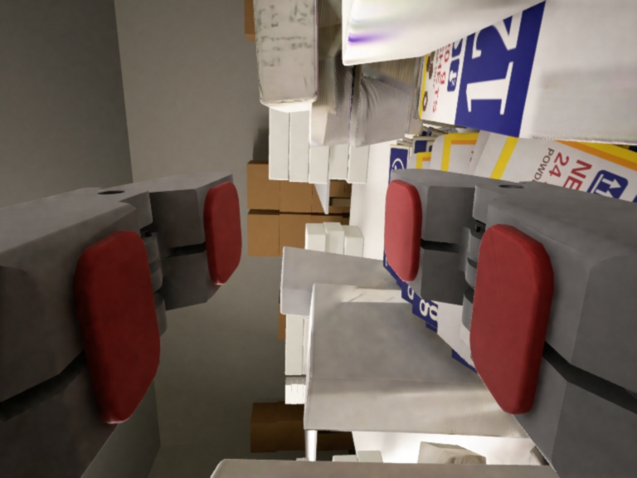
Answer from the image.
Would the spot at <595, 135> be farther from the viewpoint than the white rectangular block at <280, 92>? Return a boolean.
False

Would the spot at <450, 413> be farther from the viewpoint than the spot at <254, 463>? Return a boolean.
True

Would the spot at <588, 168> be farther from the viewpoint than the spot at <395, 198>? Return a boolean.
True

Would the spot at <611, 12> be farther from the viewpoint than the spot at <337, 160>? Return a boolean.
False

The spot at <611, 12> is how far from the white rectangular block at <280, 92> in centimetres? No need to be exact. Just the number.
21

